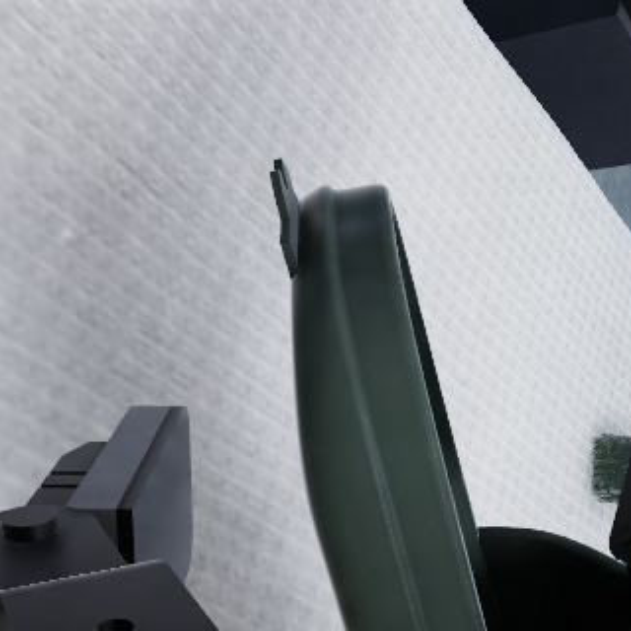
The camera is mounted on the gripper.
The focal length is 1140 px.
end effector aim correction toward the spot at pixel 119,221	2.9 inches left, then 0.3 inches up
TCP to the spot at pixel 119,221 along tool axis	7.4 inches
forward gap from the fingertips along the gripper's pointing direction to the spot at pixel 257,602	7.8 inches
Gripper-view vertical move to the spot at pixel 257,602	down
hand lateral shift for the spot at pixel 257,602	1.5 inches left
